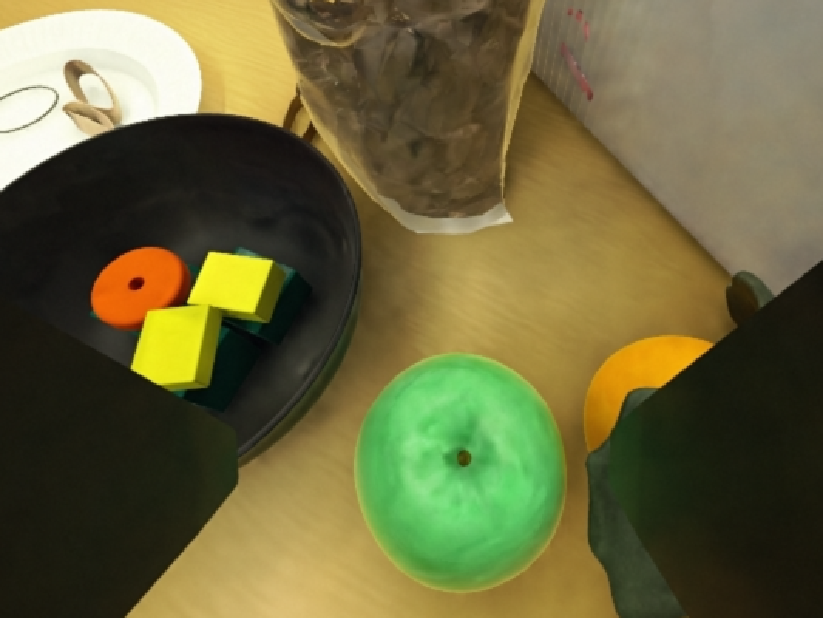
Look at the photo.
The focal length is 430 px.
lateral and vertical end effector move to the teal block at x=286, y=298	7.6 cm left, 0.6 cm up
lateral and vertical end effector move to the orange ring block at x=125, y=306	13.8 cm left, 0.7 cm up
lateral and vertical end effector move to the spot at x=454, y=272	0.5 cm right, 1.3 cm up
